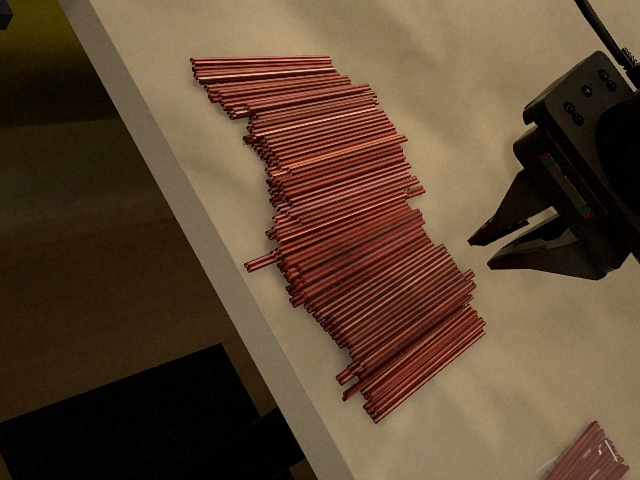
The depth of the red straw at <359, 384> is 16.9 in.
From the lens, the surface at <316, 103> is about 21.4 in away.
The camera's distance to the surface at <378, 206> comes out to 20.5 in.
A straight line from the surface at <247, 464> to the red straw at <359, 384> would be 24.1 in long.
From the viewpoint of this photo, the surface at <81, 416> is 44.8 in away.
Of the pair the surface at <537, 109> and the surface at <247, 464>, the one farther out is the surface at <247, 464>.
The surface at <598, 257> appears at a camera distance of 14.1 in.
